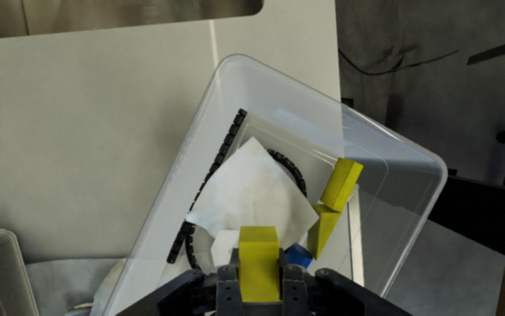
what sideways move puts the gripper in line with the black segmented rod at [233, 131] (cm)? Just about 2.6 centimetres left.
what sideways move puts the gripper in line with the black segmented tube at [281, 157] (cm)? Just about 2.9 centimetres right.
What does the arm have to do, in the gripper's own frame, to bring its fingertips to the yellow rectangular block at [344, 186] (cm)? It's 10.0 centimetres right, 5.3 centimetres up and 6.8 centimetres forward in the gripper's frame.
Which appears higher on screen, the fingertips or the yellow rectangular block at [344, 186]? In the frame, the yellow rectangular block at [344, 186] appears higher than the fingertips.
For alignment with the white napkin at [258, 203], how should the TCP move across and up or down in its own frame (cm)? Go 0.2 centimetres right and 3.0 centimetres up.
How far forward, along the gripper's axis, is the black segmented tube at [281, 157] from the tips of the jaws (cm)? Approx. 8.0 centimetres.
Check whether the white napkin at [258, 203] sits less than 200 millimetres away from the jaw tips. Yes.
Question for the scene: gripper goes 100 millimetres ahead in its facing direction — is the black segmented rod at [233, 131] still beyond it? No.
